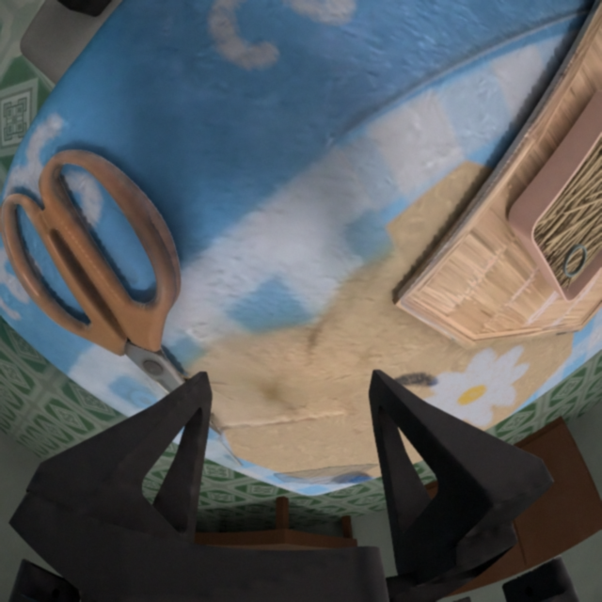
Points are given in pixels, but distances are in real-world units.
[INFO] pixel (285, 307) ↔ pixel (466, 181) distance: 114 millimetres
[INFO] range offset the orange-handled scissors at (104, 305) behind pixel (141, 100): 53 millimetres
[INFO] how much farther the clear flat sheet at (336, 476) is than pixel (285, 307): 132 millimetres
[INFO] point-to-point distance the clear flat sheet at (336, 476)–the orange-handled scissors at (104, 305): 289 millimetres
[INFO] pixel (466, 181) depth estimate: 119 millimetres
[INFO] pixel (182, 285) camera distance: 148 millimetres
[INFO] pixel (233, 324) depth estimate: 165 millimetres
